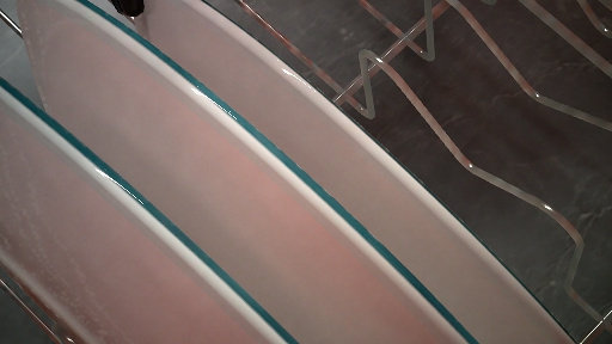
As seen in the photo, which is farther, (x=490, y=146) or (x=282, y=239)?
(x=490, y=146)

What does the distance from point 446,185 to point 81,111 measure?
0.690 feet

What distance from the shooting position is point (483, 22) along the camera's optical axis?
558 millimetres

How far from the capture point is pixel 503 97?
546mm

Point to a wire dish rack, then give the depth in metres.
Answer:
(403, 41), 0.518 metres

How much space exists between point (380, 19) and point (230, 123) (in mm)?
227

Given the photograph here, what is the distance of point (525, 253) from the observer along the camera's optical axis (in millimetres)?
523

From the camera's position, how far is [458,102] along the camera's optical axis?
54.4cm

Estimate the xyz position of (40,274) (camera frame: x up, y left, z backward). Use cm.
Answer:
(-2.1, 5.5, -33.2)

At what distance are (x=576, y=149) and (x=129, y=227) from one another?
0.276 m

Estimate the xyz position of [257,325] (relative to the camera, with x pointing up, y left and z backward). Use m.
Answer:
(-0.027, 0.009, -0.285)

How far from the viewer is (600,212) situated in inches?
20.92

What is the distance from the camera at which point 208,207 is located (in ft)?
1.036

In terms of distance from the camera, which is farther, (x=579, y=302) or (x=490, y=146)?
(x=490, y=146)

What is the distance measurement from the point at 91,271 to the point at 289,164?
0.147 ft

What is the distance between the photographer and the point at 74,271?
315 mm

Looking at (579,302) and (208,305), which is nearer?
(208,305)

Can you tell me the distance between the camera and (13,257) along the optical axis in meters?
0.346
